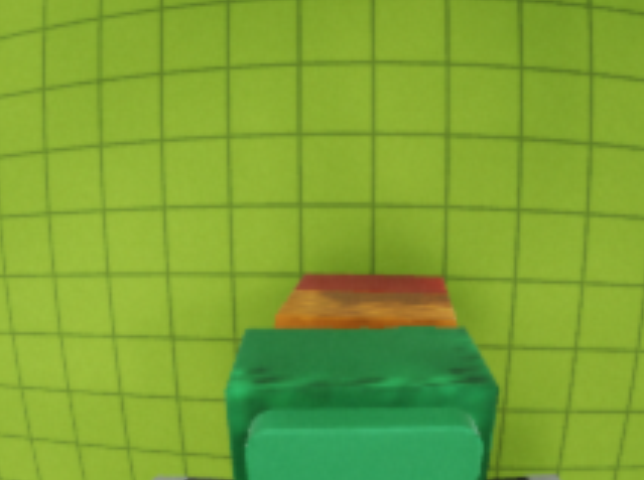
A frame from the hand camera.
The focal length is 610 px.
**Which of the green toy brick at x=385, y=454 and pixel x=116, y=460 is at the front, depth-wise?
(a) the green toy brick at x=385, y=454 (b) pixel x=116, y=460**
a

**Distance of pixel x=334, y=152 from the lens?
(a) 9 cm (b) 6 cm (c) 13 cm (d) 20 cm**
c

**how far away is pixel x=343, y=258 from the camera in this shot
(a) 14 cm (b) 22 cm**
a

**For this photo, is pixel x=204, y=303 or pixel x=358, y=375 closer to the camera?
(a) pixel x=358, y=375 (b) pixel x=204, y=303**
a

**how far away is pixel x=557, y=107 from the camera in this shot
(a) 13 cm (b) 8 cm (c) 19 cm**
a

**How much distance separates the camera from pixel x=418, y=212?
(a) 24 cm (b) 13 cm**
b

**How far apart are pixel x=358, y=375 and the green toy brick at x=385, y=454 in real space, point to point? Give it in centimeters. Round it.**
1 cm

